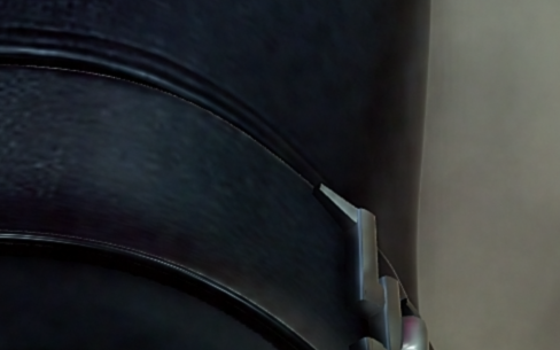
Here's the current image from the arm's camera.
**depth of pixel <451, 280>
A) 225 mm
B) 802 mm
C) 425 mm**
A)

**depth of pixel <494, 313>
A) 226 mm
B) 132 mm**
A)

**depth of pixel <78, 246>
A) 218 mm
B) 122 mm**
B)

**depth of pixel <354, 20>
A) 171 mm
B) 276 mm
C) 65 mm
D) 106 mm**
A)

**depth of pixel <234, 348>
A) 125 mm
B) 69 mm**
A)

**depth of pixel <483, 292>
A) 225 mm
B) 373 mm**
A)

